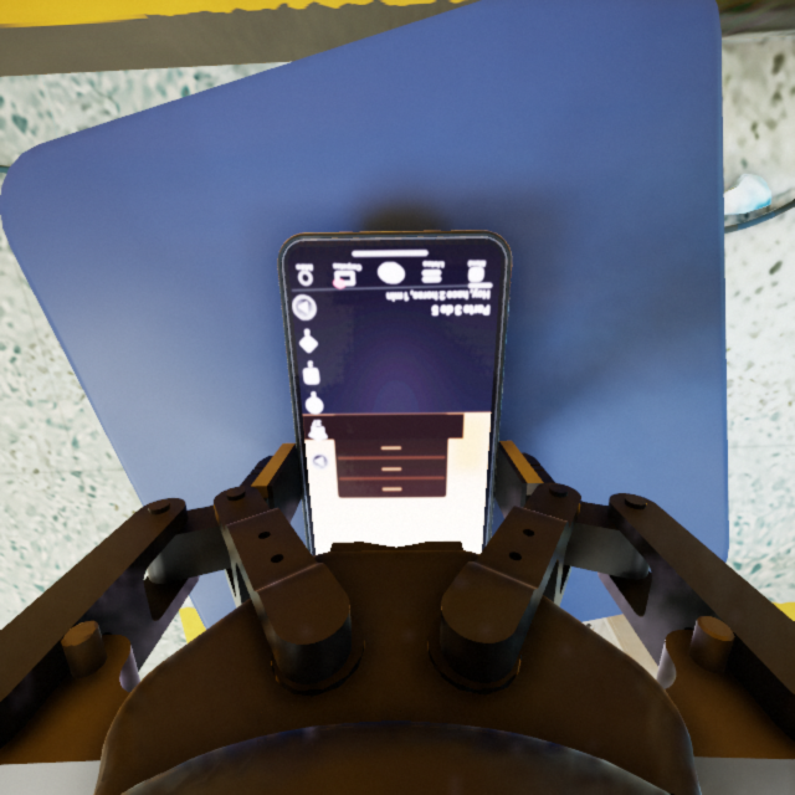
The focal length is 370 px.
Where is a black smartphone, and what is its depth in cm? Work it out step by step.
Position in the image: (357, 342)
Opposite edges: (290, 393), (502, 391)
Size in the image = √((502 − 290)² + (393 − 391)²) = 212 px
Physical size ≈ 7.6 cm
Distance from the camera = focal length × physical size ÷ size in the image = 370 × 7.6 ÷ 212 = 13.3 cm
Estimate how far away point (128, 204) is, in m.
0.143
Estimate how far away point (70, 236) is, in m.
0.146
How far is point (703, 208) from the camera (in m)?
0.143
